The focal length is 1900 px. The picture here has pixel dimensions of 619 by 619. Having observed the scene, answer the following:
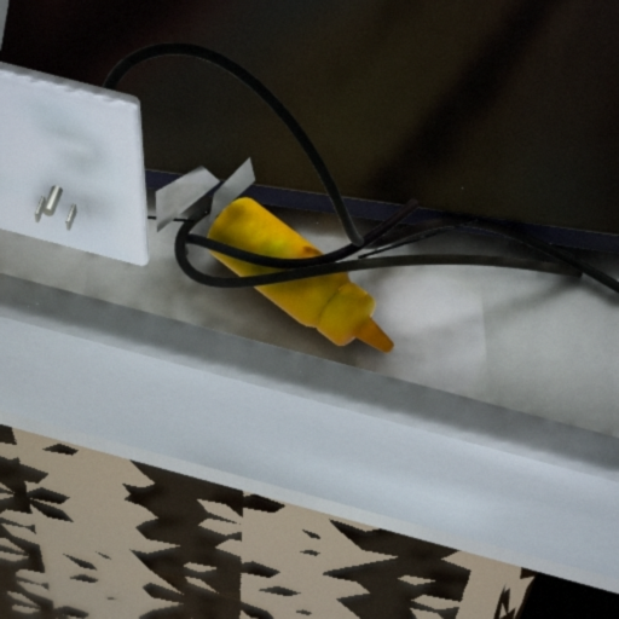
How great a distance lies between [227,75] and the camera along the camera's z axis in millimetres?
984

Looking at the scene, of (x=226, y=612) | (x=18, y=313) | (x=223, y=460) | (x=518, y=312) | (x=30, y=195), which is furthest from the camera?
(x=226, y=612)

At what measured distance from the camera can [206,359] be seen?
83.8 cm

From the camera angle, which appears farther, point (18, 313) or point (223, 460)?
point (223, 460)

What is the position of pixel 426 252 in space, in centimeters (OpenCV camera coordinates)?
(6.1, -3.0, 98.8)

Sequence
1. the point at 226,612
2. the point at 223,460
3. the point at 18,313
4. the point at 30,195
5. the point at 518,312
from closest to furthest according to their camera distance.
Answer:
the point at 30,195, the point at 18,313, the point at 223,460, the point at 518,312, the point at 226,612

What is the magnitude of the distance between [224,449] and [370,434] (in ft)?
0.293

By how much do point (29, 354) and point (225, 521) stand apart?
6.88 inches

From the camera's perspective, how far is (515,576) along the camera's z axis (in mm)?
950

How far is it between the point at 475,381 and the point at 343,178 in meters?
0.125

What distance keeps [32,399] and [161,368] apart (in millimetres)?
98

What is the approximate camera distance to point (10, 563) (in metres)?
1.173

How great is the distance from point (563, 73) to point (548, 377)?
0.524 feet

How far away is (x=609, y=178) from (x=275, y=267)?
18.2cm

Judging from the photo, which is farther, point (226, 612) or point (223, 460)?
point (226, 612)

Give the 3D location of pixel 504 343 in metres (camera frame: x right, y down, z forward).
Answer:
(0.099, 0.018, 0.963)

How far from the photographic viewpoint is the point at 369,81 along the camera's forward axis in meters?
0.983

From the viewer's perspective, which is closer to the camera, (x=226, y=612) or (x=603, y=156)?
(x=603, y=156)

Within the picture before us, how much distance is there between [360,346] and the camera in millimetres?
959

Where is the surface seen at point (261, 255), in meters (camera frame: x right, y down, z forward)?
(-0.024, -0.027, 0.936)

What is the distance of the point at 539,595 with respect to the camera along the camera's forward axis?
1829mm

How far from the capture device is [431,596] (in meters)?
1.005

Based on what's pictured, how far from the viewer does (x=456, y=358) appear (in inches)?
37.73
